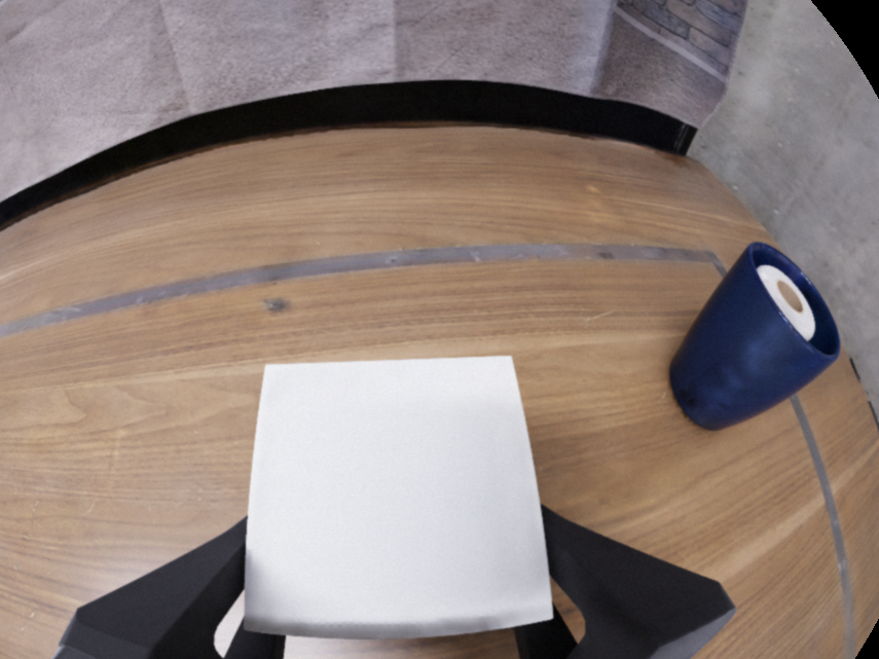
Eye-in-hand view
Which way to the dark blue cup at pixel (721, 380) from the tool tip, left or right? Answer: Right
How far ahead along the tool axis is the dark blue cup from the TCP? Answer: 4.7 centimetres
